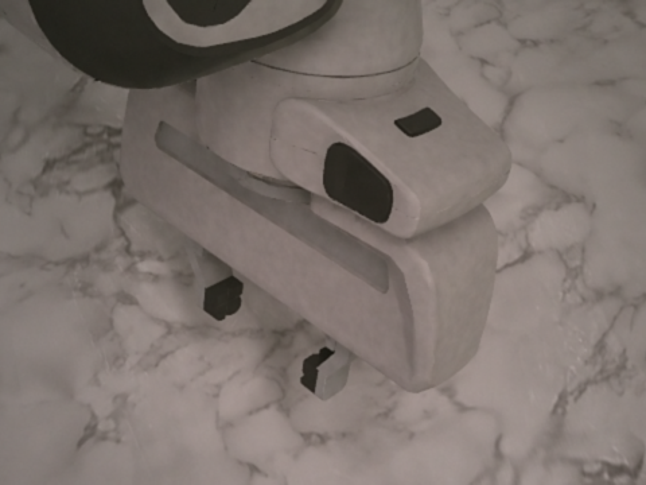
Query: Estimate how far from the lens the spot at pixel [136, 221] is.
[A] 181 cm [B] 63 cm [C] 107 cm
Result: [B]
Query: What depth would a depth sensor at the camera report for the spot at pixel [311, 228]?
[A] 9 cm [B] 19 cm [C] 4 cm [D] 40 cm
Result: [D]
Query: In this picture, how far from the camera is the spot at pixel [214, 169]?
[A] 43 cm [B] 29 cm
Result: [A]
